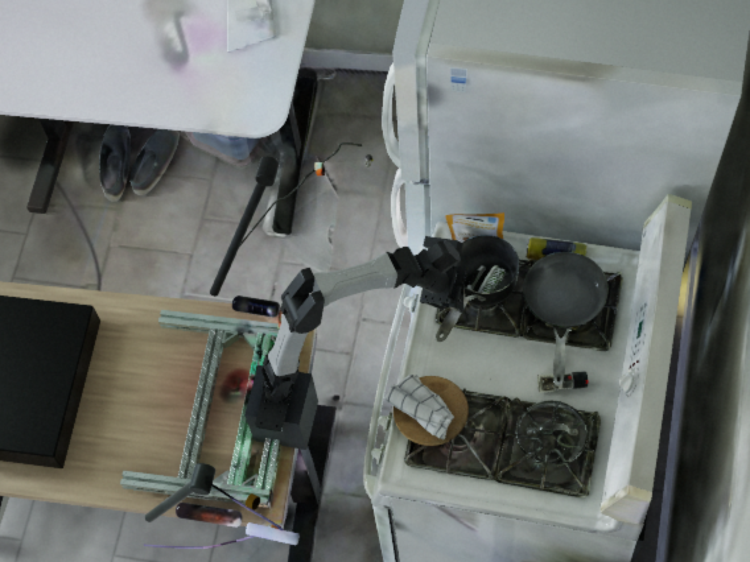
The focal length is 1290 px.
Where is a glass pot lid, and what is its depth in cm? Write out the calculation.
Position in the image: (547, 439)
Edges: (514, 433), (587, 433)
Size in the image = 587 - 514 = 73 px
Physical size ≈ 17.0 cm
Depth = focal length × physical size / size in the image = 1290 × 17.0 / 73 = 300.4 cm
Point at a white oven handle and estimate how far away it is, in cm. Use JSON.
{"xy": [384, 371], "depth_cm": 336.7}
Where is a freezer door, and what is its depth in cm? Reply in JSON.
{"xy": [409, 29], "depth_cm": 285.2}
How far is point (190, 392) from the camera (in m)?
3.441
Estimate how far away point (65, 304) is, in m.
3.473
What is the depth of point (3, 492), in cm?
337.4
